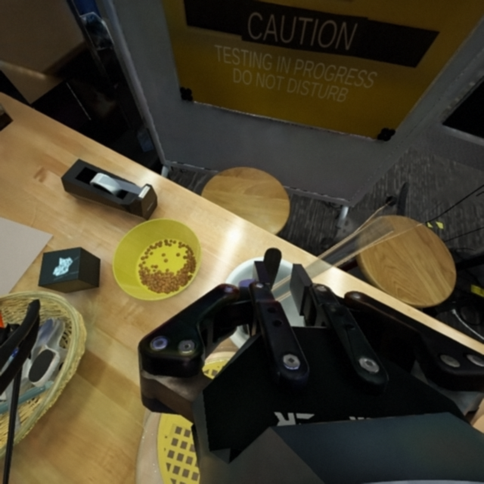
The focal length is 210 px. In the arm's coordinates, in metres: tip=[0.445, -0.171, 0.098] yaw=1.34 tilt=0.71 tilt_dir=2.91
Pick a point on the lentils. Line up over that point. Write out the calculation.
Lentils: pixel (175, 287)
Spot straight below the gripper: (267, 285)
Error right in the image: about -0.118 m
Error up in the image: about 0.016 m
Image right, in the arm's axes = (cos(yaw), sin(yaw)) = (cos(1.34), sin(1.34)) = (0.229, 0.973)
Image up, in the arm's axes = (-sin(yaw), cos(yaw)) = (-0.973, 0.229)
Move = error right * image right + error up * image up = -0.118 * (0.229, 0.973) + 0.016 * (-0.973, 0.229) = (-0.043, -0.111) m
Target = tip + move = (0.445, -0.171) + (-0.043, -0.111) = (0.402, -0.282) m
Length of the move = sqrt((-0.043)^2 + (-0.111)^2) = 0.119 m
Lined up already (within 0.02 m)? 0.119 >= 0.02, so no
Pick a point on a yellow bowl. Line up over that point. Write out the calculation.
Yellow bowl: pixel (130, 283)
Spot straight below the gripper: (267, 285)
Error right in the image: about -0.178 m
Error up in the image: about 0.014 m
Image right, in the arm's axes = (cos(yaw), sin(yaw)) = (cos(1.34), sin(1.34)) = (0.229, 0.973)
Image up, in the arm's axes = (-sin(yaw), cos(yaw)) = (-0.973, 0.229)
Move = error right * image right + error up * image up = -0.178 * (0.229, 0.973) + 0.014 * (-0.973, 0.229) = (-0.054, -0.170) m
Target = tip + move = (0.445, -0.171) + (-0.054, -0.170) = (0.391, -0.341) m
Length of the move = sqrt((-0.054)^2 + (-0.170)^2) = 0.178 m
Lined up already (within 0.02 m)? 0.178 >= 0.02, so no
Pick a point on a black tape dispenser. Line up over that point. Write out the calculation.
Black tape dispenser: pixel (100, 192)
Spot straight below the gripper: (267, 285)
Error right in the image: about -0.249 m
Error up in the image: about 0.147 m
Image right, in the arm's axes = (cos(yaw), sin(yaw)) = (cos(1.34), sin(1.34)) = (0.229, 0.973)
Image up, in the arm's axes = (-sin(yaw), cos(yaw)) = (-0.973, 0.229)
Move = error right * image right + error up * image up = -0.249 * (0.229, 0.973) + 0.147 * (-0.973, 0.229) = (-0.200, -0.209) m
Target = tip + move = (0.445, -0.171) + (-0.200, -0.209) = (0.245, -0.380) m
Length of the move = sqrt((-0.200)^2 + (-0.209)^2) = 0.289 m
Lined up already (within 0.02 m)? 0.289 >= 0.02, so no
